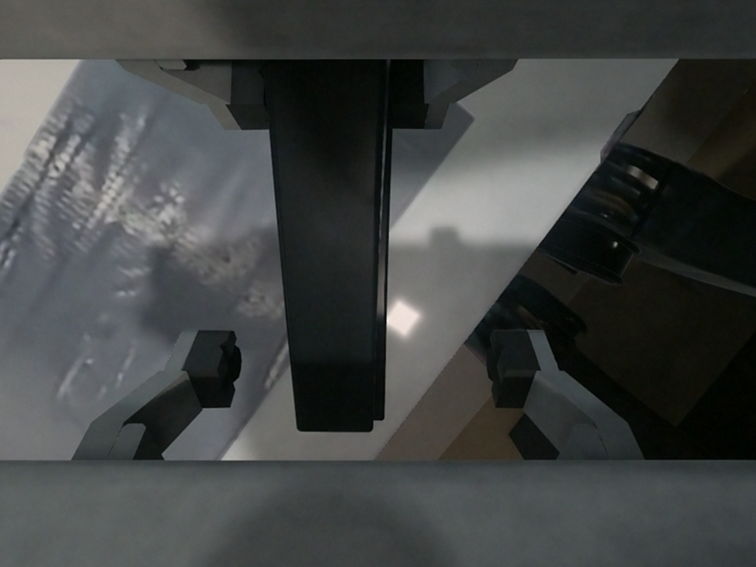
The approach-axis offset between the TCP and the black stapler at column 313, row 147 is 1 cm.
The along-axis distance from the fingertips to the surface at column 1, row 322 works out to 9 cm.
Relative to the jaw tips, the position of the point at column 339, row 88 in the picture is higher.
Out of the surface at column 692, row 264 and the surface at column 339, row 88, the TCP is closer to the surface at column 339, row 88.
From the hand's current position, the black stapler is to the left.
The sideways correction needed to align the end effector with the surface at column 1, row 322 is 21 cm left.
